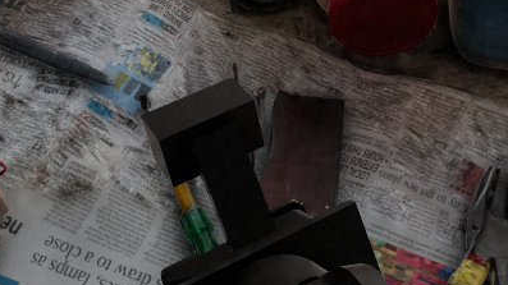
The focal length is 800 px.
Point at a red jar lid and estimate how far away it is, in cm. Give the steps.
Position in the image: (375, 12)
Endpoints: (326, 7), (437, 7)
Size in the image = 437 - 326 = 111 px
Physical size ≈ 7.4 cm
Distance from the camera = focal length * physical size / size in the image = 800 * 7.4 / 111 = 53.3 cm
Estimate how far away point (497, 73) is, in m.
0.58
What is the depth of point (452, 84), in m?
0.57
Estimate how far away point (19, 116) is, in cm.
54.9
